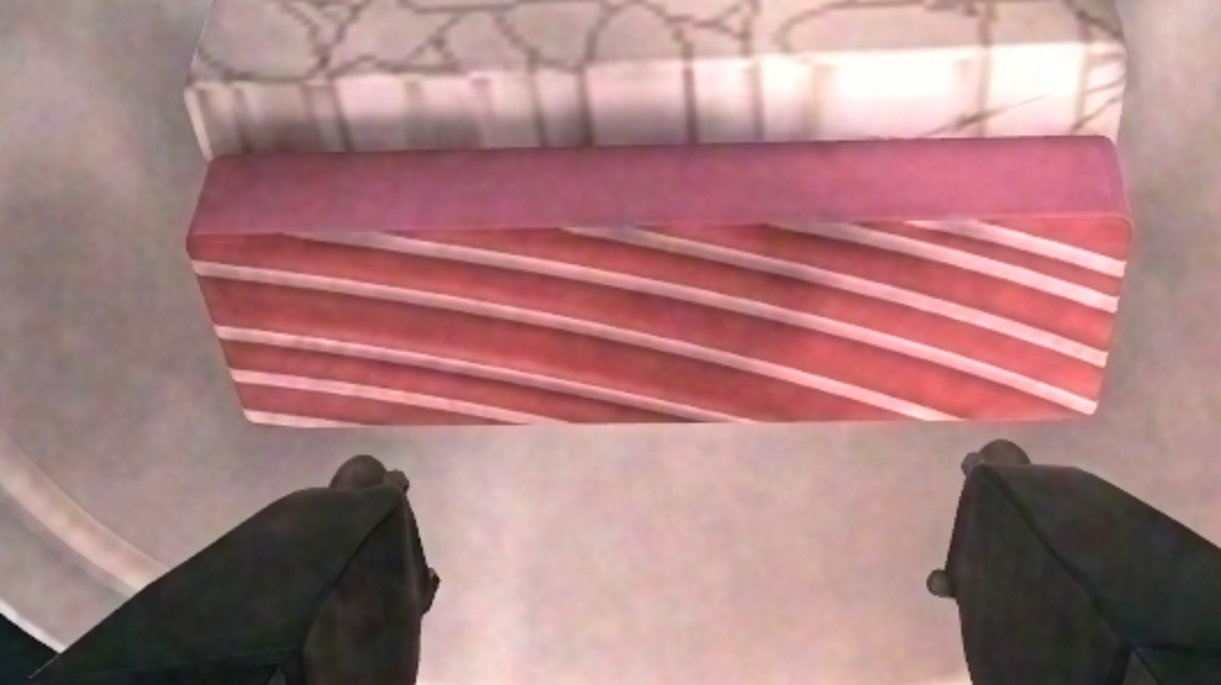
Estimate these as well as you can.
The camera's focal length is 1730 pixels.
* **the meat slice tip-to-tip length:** 7.5 cm
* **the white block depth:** 14.0 cm
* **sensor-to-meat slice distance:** 14.1 cm
